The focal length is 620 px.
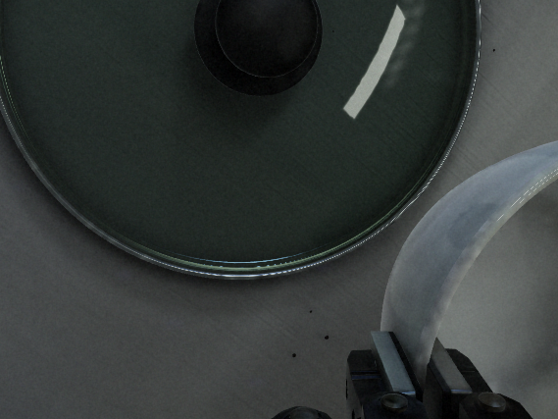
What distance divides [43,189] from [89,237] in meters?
0.03

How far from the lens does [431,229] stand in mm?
166

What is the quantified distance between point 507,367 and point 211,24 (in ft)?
0.62

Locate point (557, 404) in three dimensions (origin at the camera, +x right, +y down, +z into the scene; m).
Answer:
(0.101, 0.070, 0.223)

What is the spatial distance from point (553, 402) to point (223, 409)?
0.18 metres

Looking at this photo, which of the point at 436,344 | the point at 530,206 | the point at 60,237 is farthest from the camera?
the point at 60,237

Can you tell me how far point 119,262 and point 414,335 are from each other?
0.690 feet

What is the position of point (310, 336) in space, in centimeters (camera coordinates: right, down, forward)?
(1.8, 7.2, 34.9)

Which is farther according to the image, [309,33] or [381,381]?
[309,33]

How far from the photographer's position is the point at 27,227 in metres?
0.31

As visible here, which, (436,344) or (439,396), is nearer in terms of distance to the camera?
(439,396)

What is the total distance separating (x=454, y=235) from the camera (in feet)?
0.49

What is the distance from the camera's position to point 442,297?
14.0 cm

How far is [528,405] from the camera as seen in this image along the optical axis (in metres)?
0.23

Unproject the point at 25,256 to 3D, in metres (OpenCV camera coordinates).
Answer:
(-0.128, 0.024, 0.311)

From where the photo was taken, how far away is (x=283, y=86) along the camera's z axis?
28.9cm

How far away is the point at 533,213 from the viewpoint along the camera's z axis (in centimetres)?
22.1

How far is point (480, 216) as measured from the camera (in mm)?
144

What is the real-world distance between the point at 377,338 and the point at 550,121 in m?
0.25

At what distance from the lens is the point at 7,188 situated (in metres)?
0.30

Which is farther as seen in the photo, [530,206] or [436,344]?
[530,206]

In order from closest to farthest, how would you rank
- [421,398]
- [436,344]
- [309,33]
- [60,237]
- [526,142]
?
[421,398] → [436,344] → [309,33] → [60,237] → [526,142]
